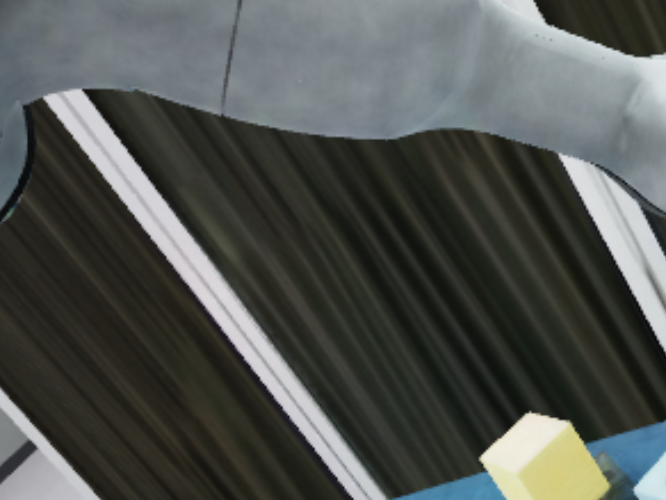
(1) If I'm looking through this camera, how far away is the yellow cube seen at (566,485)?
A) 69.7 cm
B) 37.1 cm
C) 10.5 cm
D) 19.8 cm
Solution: A
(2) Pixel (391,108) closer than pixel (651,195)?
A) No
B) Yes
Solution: B
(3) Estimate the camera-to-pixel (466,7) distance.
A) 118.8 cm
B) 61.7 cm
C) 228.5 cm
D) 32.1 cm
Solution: D
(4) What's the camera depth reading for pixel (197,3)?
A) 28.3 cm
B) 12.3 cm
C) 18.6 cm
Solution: A
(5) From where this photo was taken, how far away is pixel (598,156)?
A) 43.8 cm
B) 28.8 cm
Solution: A
